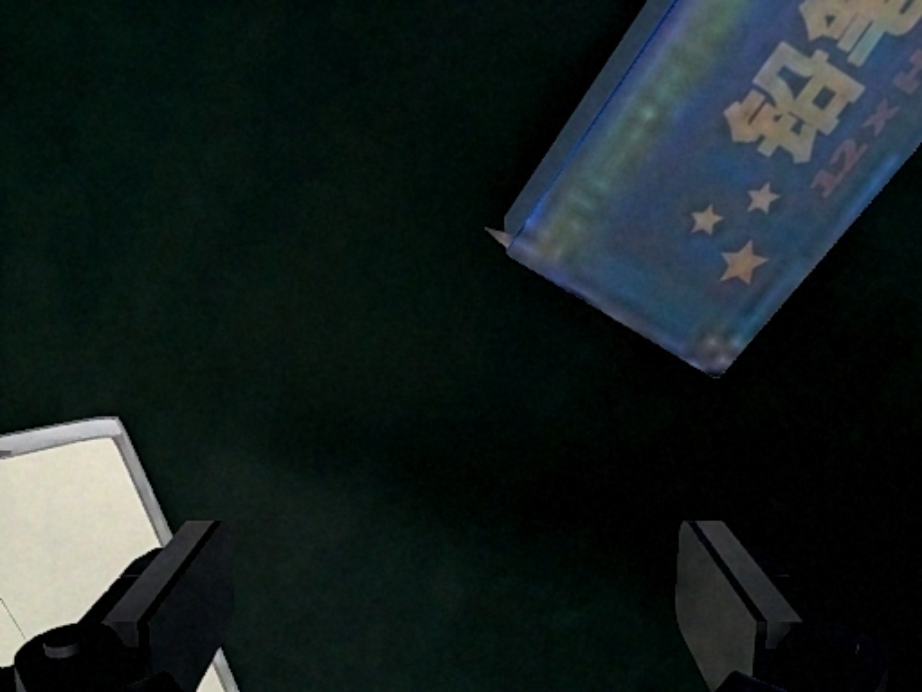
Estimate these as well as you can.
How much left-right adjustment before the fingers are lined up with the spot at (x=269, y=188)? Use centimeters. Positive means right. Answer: -4.3
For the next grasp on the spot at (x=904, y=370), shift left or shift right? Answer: right
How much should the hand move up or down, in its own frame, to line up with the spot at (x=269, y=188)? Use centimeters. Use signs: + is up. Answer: 7.1
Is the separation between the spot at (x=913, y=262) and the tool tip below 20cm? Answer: Yes
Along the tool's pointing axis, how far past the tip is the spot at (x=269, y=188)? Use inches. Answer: 1.6
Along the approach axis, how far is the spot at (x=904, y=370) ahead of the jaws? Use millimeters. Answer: 44
